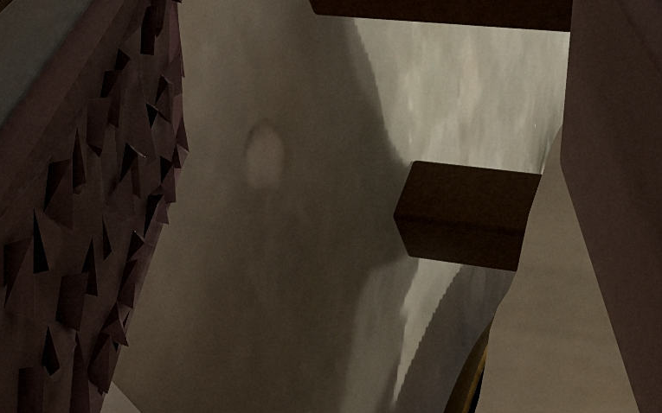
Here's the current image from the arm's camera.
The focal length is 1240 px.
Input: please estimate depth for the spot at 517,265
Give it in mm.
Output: 652 millimeters
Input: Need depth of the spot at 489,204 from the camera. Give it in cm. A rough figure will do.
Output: 64 centimeters
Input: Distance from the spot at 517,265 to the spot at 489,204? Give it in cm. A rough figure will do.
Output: 4 centimeters
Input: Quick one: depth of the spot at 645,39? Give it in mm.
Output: 70 millimeters
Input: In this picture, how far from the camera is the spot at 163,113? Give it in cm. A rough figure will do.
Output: 9 centimeters
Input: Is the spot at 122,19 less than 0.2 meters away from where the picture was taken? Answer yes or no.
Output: yes
